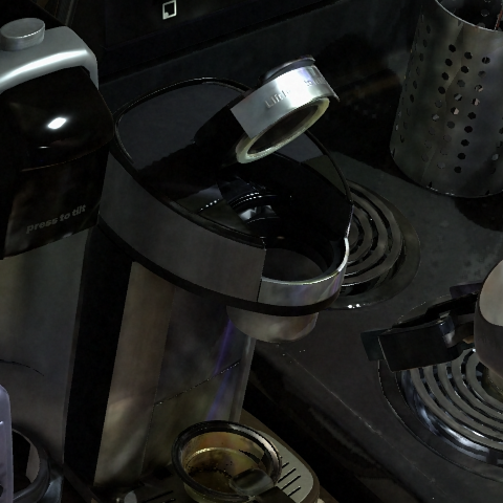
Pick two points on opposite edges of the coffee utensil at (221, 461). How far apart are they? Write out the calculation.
Physical size ~ 8.8 cm
Opposite edges: (171, 461), (281, 461)
Apparent size = 281 - 171 = 110 px
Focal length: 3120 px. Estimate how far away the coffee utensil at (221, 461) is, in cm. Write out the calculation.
Distance = focal length * physical size / apparent size = 3120 * 8.8 / 110 = 249.6 cm
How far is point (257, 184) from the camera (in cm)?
231.4
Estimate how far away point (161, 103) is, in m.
2.32
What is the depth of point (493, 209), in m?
2.76
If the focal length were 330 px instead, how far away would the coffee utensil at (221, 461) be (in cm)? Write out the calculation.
Distance = focal length * physical size / apparent size = 330 * 8.8 / 110 = 26.4 cm
